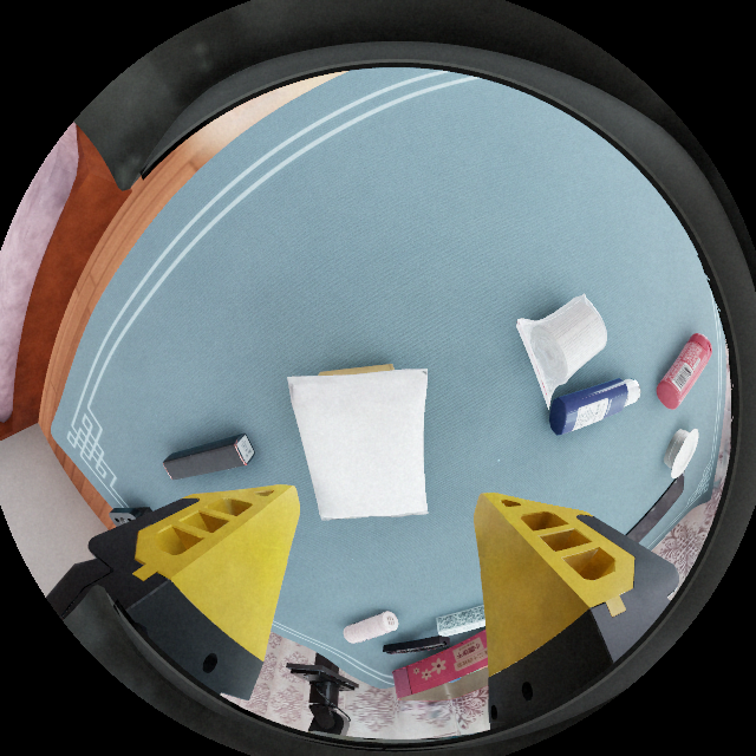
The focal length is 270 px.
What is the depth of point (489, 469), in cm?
18.6
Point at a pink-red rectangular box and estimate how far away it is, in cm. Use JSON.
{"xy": [467, 658], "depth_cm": 23.3}
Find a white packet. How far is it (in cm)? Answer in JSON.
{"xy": [344, 442], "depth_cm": 10.4}
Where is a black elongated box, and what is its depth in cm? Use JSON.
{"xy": [238, 456], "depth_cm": 15.8}
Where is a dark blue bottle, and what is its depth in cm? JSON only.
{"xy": [580, 410], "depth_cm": 15.0}
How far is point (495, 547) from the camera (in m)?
0.064
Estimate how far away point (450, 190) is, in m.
0.134
